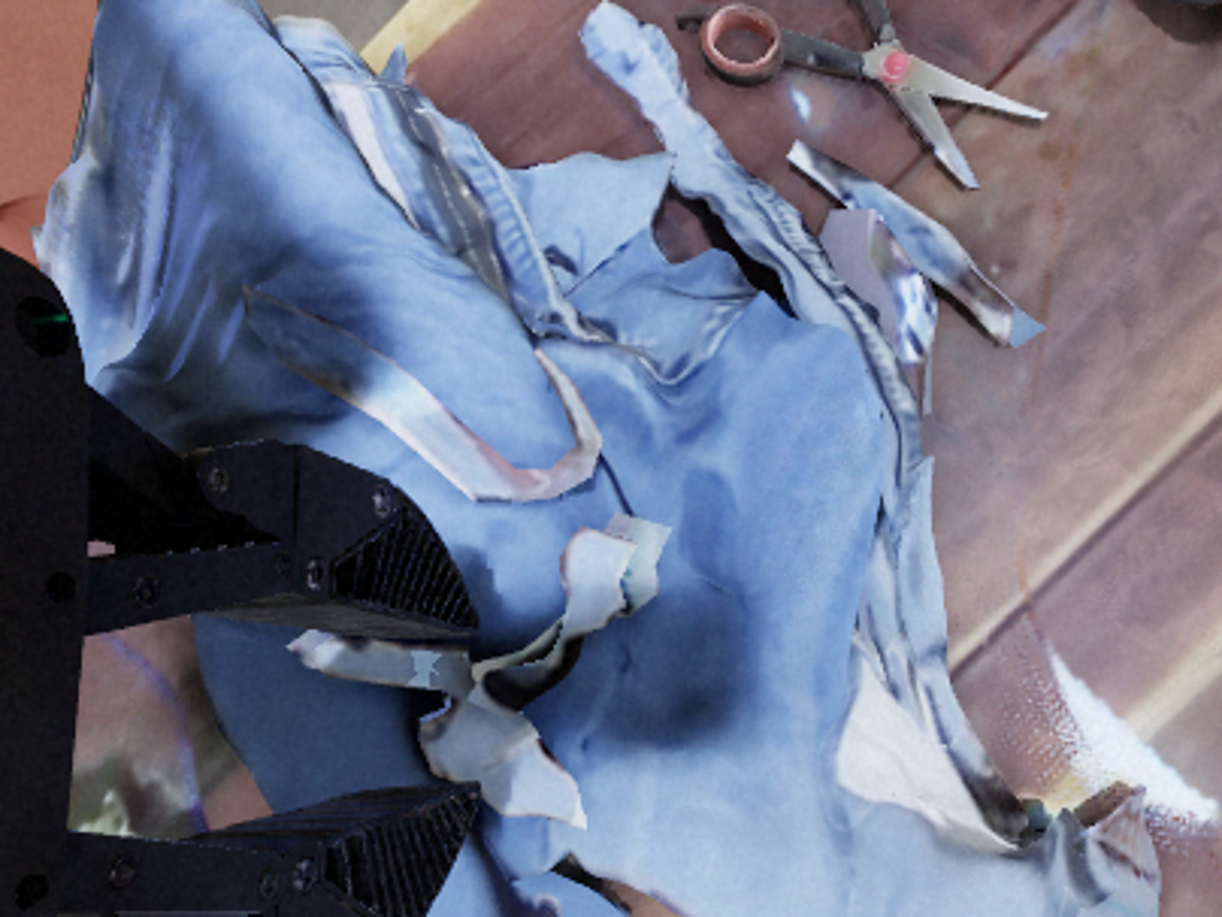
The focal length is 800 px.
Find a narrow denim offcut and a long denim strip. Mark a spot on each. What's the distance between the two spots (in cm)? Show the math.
Narrow denim offcut: at (939, 267), depth ≈ 29.5 cm
Long denim strip: at (893, 561), depth ≈ 27.4 cm
Difference in the image plane ≈ 11.1 cm
Depth difference = 29.5 - 27.4 = 2.1 cm
Total distance = √(difference in the image plane² + depth difference²) = √(11.1² + 2.1²) = 11.3 cm
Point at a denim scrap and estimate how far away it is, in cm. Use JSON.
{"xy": [615, 588], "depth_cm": 24.2}
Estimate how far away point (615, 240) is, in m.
0.307
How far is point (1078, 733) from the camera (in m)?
0.279
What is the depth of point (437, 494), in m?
0.244
